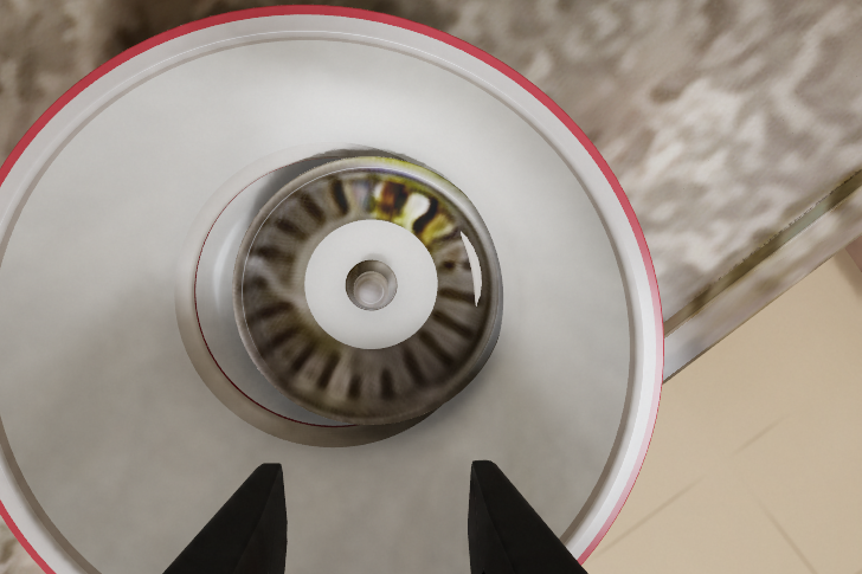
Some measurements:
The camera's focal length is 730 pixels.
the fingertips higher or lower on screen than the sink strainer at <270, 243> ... lower
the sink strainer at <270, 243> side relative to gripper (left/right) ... left
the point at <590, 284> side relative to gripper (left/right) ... right
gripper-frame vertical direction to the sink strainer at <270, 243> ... down
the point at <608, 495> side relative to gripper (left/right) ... right
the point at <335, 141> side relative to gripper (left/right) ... left
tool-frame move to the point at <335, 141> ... left by 1.3 cm, up by 1.2 cm, forward by 13.0 cm
